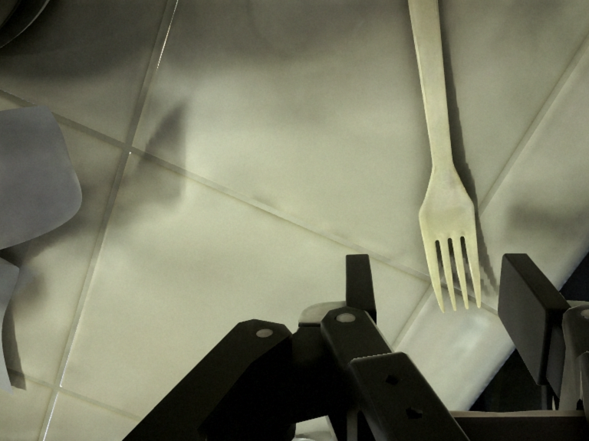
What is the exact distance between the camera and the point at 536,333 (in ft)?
0.44

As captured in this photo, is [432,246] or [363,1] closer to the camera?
[363,1]

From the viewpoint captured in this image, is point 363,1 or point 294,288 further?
point 294,288

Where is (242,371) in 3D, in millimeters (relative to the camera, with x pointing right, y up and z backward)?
(-10, -29, -104)

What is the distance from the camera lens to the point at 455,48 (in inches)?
8.26

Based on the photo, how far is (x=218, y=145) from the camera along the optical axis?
23.8 centimetres

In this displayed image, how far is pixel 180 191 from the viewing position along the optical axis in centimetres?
24.9

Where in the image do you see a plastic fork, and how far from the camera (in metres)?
[445, 201], 0.232 metres

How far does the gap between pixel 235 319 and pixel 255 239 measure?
0.05 metres

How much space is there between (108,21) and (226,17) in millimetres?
48

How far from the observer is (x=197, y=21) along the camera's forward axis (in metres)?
0.22

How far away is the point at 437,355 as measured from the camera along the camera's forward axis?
0.27 metres

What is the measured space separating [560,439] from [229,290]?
0.20 meters

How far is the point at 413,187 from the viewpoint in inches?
9.28

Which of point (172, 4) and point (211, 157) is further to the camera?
point (211, 157)

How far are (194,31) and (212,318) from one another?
138mm

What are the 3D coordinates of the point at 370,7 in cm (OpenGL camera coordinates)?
(2.9, 8.2, -20.7)

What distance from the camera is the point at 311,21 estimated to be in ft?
0.70
